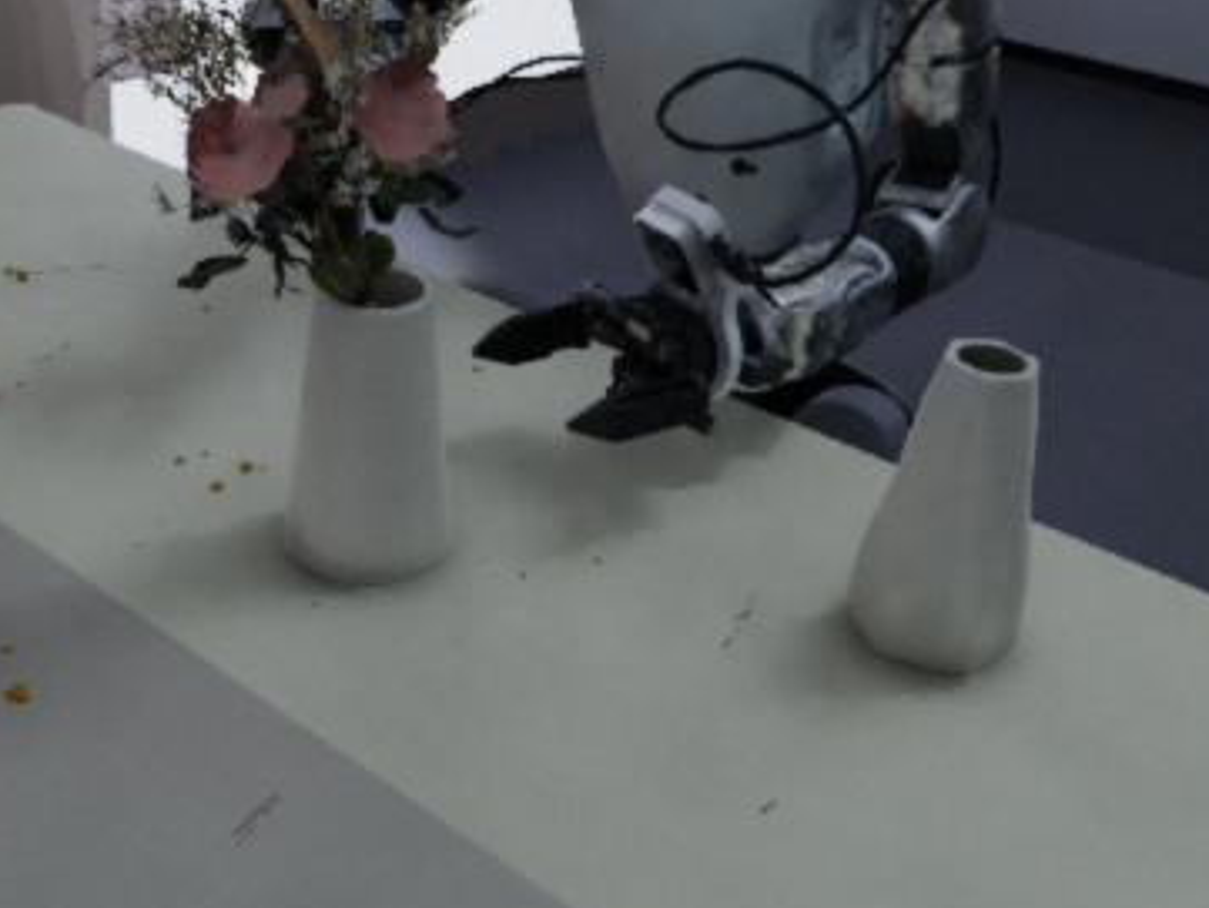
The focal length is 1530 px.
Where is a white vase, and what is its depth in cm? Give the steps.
Pixel: (976, 557)
Endpoints: (919, 666), (1000, 342)
Apparent size = √((1000 - 919)² + (666 - 342)²) = 334 px
Real size ≈ 15.2 cm
Distance from the camera = focal length × real size / apparent size = 1530 × 15.2 / 334 = 69.6 cm
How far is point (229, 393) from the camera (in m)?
0.89
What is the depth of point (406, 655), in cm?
68.7
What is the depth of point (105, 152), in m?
1.24
